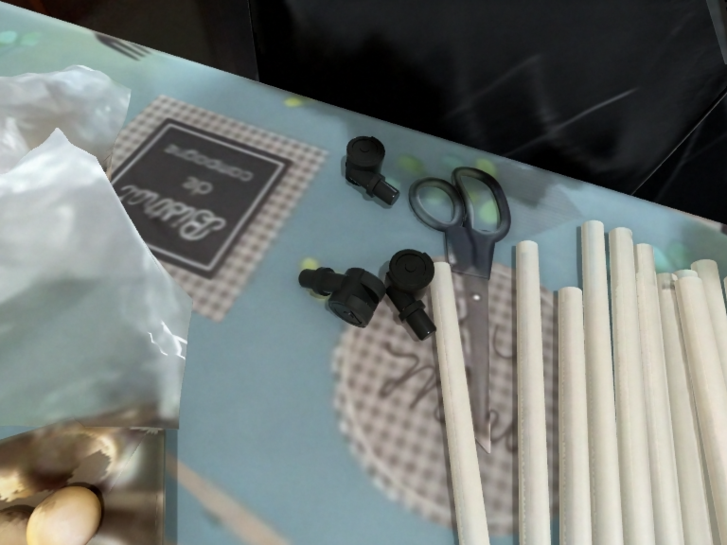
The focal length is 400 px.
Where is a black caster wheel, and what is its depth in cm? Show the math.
Pixel: (355, 296)
Edge pixels: (307, 268), (376, 307)
Apparent span = √((376 - 307)² + (307 - 268)²) = 79 px
Physical span ≈ 5.3 cm
Distance from the camera = focal length × physical span / apparent span = 400 × 5.3 / 79 = 26.8 cm
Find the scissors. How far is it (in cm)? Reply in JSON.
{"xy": [471, 246], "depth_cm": 29.4}
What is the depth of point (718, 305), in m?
0.277
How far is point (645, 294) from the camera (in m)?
0.279
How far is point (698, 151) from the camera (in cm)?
38.0
